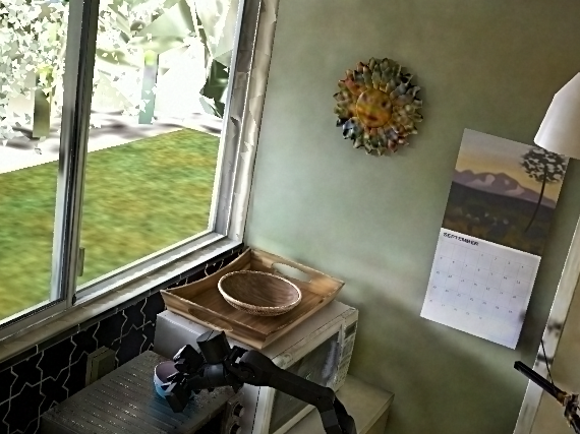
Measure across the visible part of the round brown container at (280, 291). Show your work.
Physical span ≈ 24.7 cm
Opposite edges: (217, 285), (300, 301)
Span in the image = √((300 − 217)² + (301 − 285)²) = 85 px
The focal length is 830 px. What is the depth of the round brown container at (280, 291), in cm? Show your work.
Distance = focal length × physical span ÷ span in the image = 830 × 24.7 ÷ 85 = 241.2 cm
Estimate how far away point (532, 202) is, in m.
2.35
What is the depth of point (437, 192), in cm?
250.4
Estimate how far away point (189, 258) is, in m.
2.70
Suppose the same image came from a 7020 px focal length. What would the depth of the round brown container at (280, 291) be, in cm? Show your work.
Distance = focal length × physical span ÷ span in the image = 7020 × 24.7 ÷ 85 = 2039.9 cm
